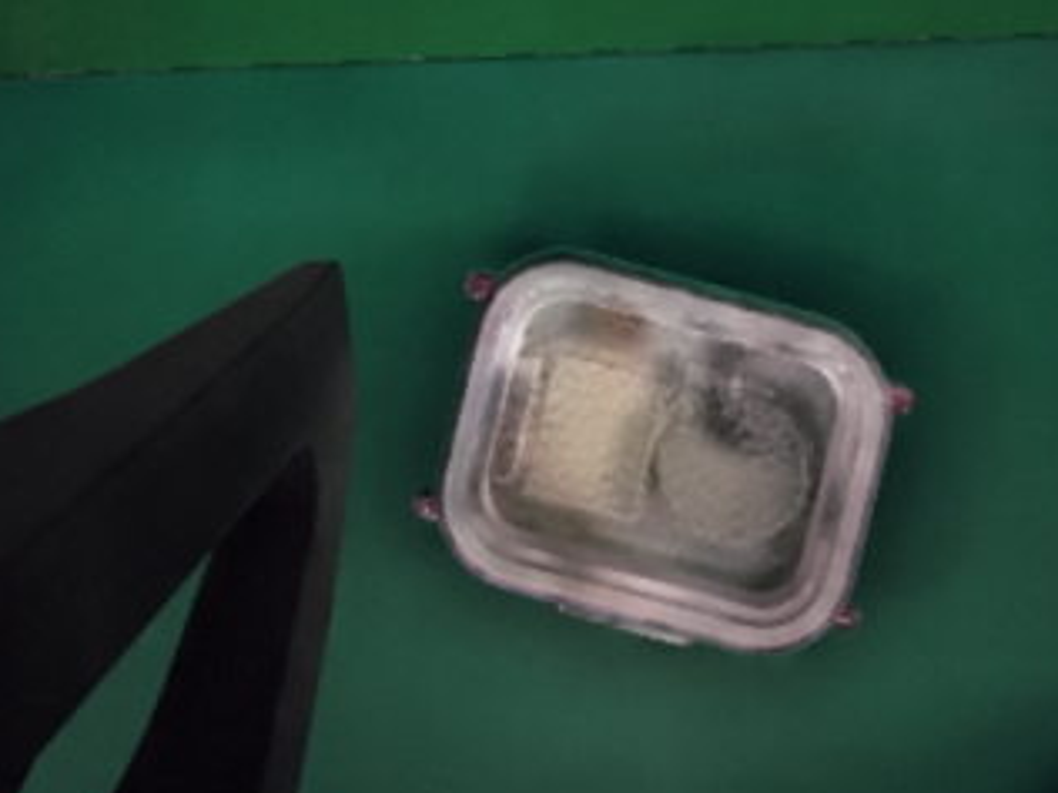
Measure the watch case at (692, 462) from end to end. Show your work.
True size ≈ 4.6 cm
Edges: (452, 402), (873, 507)
Apparent size = √((873 − 452)² + (507 − 402)²) = 434 px
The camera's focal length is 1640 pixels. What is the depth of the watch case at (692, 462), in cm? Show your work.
Distance from the camera = focal length × true size ÷ apparent size = 1640 × 4.6 ÷ 434 = 17.4 cm
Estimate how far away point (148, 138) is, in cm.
18.5
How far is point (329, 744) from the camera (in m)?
0.186
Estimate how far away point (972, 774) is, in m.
0.187
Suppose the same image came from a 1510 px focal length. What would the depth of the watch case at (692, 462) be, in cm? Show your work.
Distance from the camera = focal length × true size ÷ apparent size = 1510 × 4.6 ÷ 434 = 16.0 cm
